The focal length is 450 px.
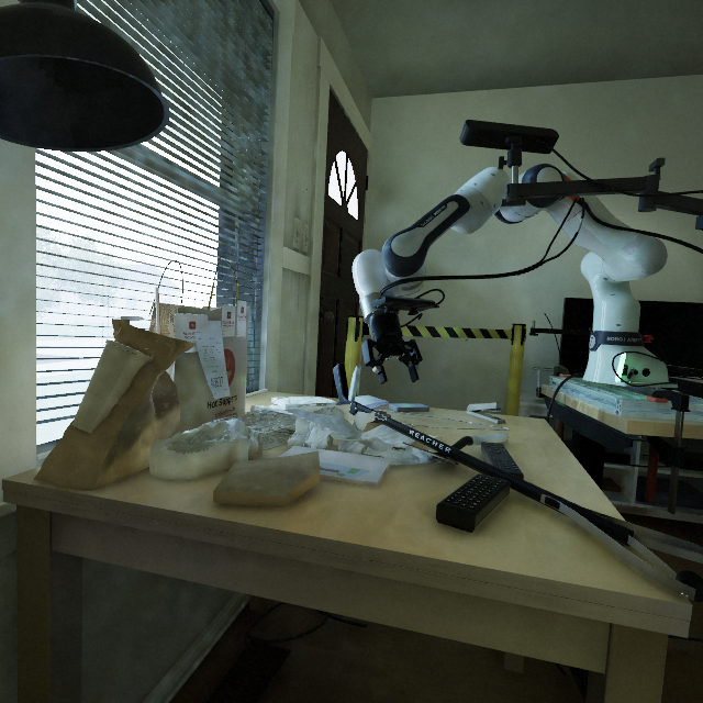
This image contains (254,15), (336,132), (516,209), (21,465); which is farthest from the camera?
(336,132)

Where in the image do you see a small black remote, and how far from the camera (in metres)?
(454,513), 0.586 metres

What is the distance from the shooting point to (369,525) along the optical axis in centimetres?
58.4

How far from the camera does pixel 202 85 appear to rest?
1.182 m

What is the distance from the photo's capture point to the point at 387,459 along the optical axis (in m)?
0.825

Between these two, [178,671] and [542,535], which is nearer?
[542,535]

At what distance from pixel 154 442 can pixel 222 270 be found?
97.7cm

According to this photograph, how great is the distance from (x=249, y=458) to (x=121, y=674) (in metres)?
0.693

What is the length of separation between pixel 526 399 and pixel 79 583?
2248 millimetres

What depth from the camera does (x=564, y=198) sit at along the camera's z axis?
112.6 centimetres

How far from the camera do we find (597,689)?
0.517 m

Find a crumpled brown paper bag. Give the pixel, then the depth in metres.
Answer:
(130, 392), 0.708 metres

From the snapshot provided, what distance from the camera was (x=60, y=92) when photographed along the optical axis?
583 mm

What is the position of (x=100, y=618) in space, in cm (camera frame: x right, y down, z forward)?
(-52.9, 56.4, 94.3)

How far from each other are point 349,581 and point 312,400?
740 millimetres

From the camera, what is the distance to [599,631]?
1.622ft

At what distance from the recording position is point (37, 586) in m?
0.691

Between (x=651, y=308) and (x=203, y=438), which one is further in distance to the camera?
(x=651, y=308)

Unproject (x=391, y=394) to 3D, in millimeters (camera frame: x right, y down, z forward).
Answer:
(269, 291, 3003)

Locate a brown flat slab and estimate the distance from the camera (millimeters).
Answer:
(256, 488), 632 millimeters
